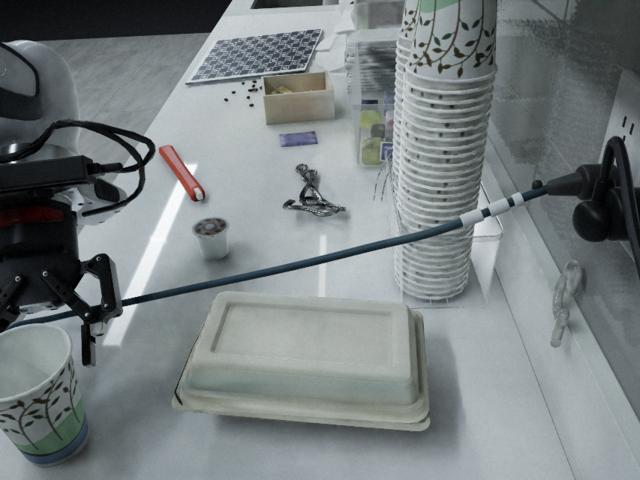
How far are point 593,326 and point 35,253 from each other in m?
0.515

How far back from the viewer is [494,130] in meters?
0.795

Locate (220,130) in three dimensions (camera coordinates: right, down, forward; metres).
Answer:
(-0.201, -0.223, 1.147)

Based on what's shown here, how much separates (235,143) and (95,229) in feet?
1.112

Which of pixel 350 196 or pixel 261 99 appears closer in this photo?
pixel 350 196

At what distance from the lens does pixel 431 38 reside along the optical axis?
529 mm

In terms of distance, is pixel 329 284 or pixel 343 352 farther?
pixel 329 284

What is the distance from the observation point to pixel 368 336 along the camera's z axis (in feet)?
1.812

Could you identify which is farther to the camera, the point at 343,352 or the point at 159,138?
the point at 159,138

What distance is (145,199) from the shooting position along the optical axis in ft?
3.040

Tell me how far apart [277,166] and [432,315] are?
1.467 feet

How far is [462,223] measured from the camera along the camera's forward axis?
471 mm

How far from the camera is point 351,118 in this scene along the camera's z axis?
116.2cm

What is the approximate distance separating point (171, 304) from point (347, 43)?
75.5 centimetres

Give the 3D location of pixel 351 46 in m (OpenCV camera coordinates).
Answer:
(0.067, -0.415, 1.219)

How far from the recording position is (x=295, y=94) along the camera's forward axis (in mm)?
1122

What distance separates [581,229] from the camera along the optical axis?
403 millimetres
